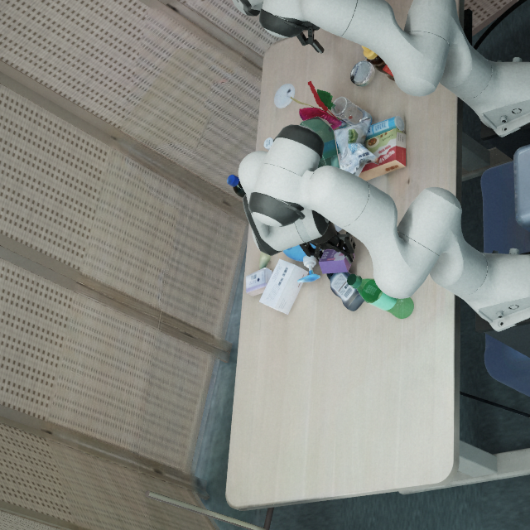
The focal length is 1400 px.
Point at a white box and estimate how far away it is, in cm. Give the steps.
Pixel: (276, 299)
Endpoints: (273, 308), (294, 264)
Span in the image = √((294 - 273)² + (308 - 264)²) = 49 px
Actual span ≈ 12.7 cm
Distance = focal length × actual span / span in the image = 1400 × 12.7 / 49 = 362.9 cm
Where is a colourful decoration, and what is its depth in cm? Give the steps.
Pixel: (306, 113)
Endpoints: (303, 120), (332, 101)
Span in the image = √((332 - 303)² + (120 - 101)²) = 35 px
Actual span ≈ 9.0 cm
Distance = focal length × actual span / span in the image = 1400 × 9.0 / 35 = 360.0 cm
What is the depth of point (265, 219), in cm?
289.1
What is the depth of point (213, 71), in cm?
431.4
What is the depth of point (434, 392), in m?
3.277
